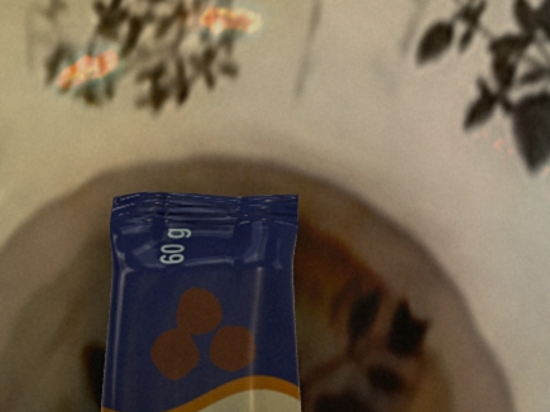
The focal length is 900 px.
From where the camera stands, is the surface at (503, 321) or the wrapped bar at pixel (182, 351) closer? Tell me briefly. The nearer one is the wrapped bar at pixel (182, 351).
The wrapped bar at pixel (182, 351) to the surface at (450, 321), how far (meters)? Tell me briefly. Straight line: 0.081 metres.
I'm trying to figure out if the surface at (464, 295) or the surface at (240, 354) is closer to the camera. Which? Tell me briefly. The surface at (240, 354) is in front.
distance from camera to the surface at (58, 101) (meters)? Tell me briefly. That's 0.238 metres.
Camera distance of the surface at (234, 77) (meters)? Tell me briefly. The camera is 0.247 metres from the surface at (234, 77).
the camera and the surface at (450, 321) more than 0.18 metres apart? yes
